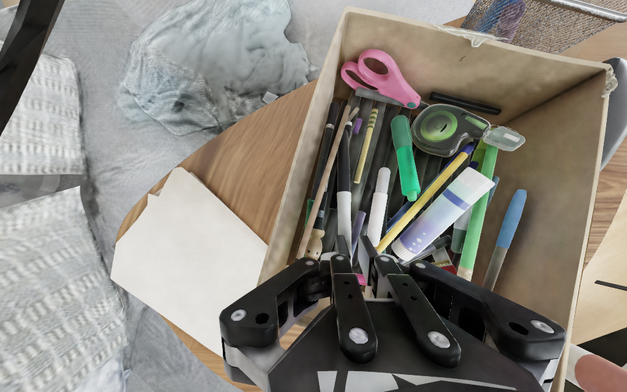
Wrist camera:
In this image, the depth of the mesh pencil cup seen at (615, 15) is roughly 148 millimeters.
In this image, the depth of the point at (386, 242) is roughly 172 millimeters.
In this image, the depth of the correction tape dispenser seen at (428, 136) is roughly 194 millimeters.
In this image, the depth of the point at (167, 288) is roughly 226 millimeters.
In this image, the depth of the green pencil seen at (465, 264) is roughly 165 millimeters.
